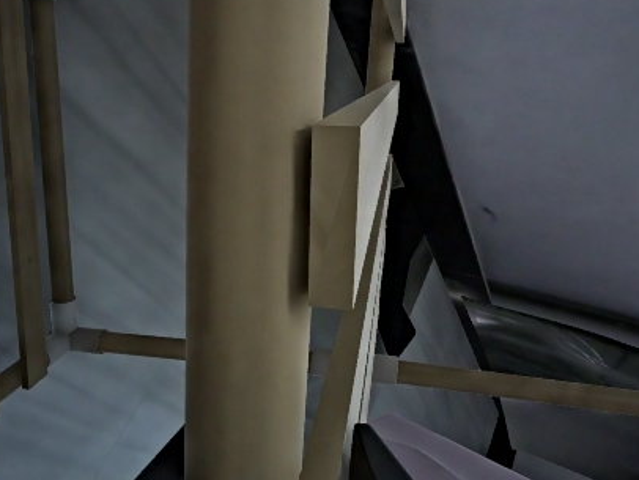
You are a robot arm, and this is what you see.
**Question:** how far is the spot at pixel (373, 232) from the wooden slat shelf rack at (260, 232) in real life
Say it as you would aloud.
**Answer:** one hundred forty-one millimetres

**Question:** I want to know how far the spot at pixel (389, 222) is from the spot at pixel (273, 392). Say it as you would aloud.
**Answer:** nine hundred sixty-eight millimetres

**Question:** How much farther away does the spot at pixel (389, 222) sit than the wooden slat shelf rack at (260, 232)? Say it as you would aloud.
**Answer:** nine hundred sixty-four millimetres

**Question:** Am I right that the spot at pixel (373, 232) is closer to the camera than the spot at pixel (273, 392), or not? Answer yes or no.
**Answer:** no

**Question:** Estimate the distance from the camera to the spot at pixel (378, 3). Say it as you would aloud.
**Answer:** three hundred fifty-four millimetres

